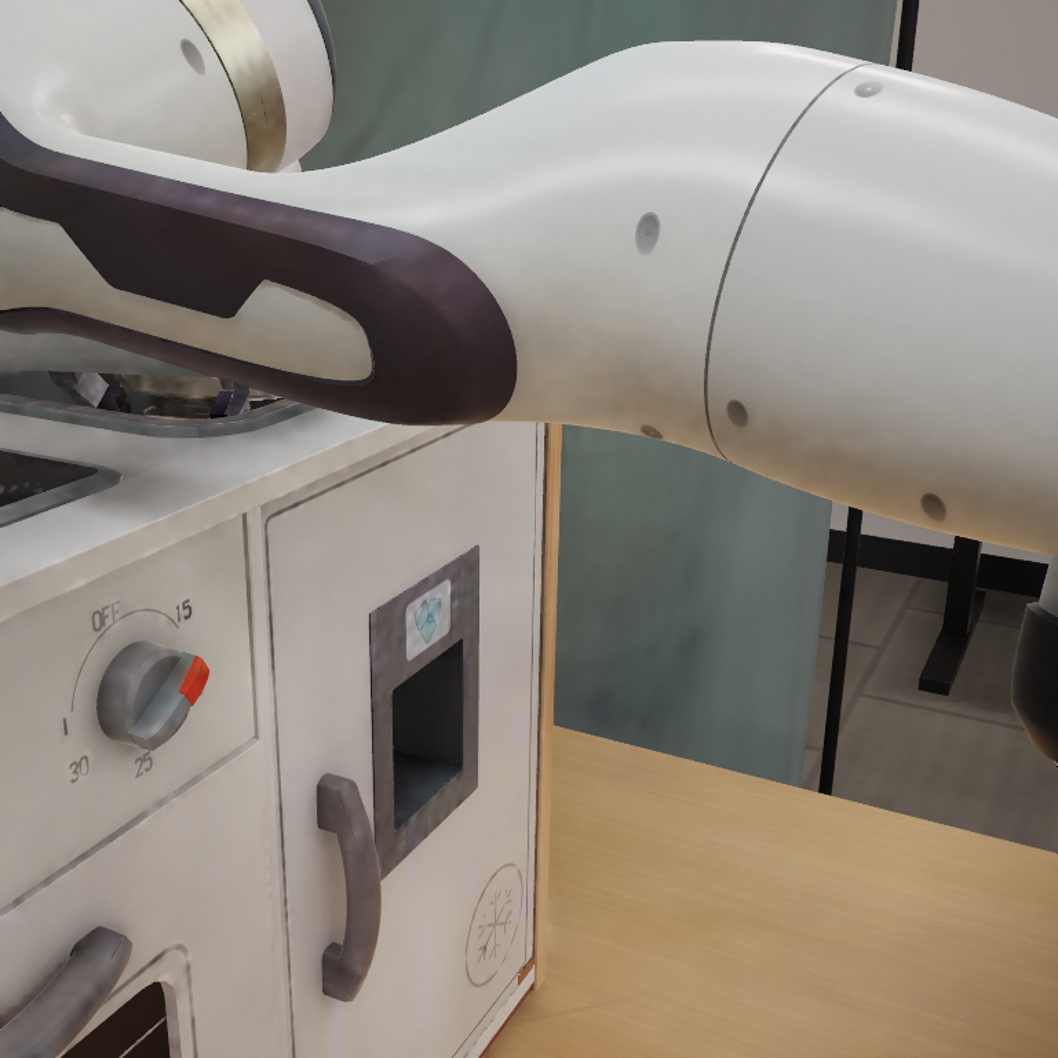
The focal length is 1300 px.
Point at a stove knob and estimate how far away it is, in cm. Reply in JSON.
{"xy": [156, 693], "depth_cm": 48.2}
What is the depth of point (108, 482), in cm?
51.1
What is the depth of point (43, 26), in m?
0.404
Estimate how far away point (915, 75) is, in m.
0.319
